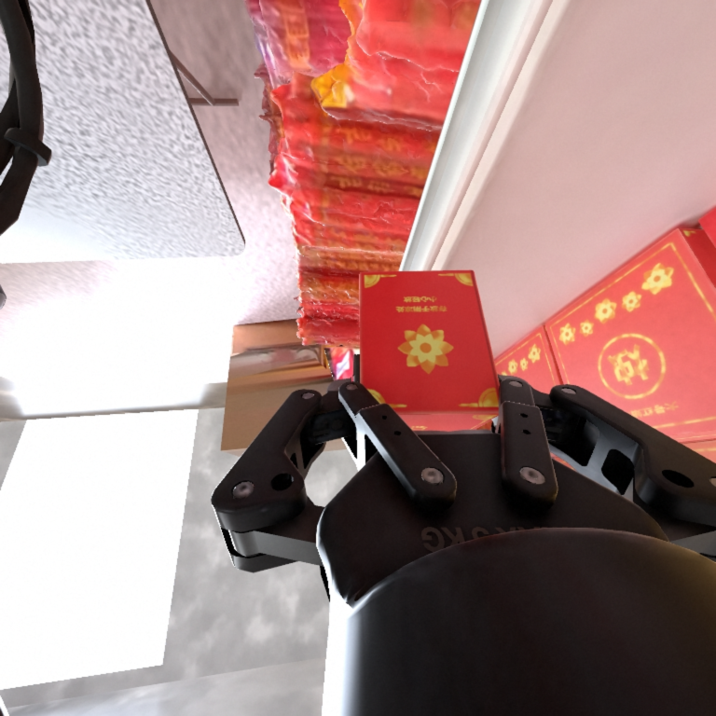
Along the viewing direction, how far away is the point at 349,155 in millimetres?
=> 451 mm
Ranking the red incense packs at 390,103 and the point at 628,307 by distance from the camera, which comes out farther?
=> the red incense packs at 390,103
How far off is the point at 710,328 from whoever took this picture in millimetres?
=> 180 mm
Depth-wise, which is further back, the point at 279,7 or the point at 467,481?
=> the point at 279,7
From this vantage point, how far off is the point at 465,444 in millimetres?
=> 93 mm
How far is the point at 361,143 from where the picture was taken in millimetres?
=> 430 mm
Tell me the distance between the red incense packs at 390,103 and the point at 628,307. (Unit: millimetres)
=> 352 mm
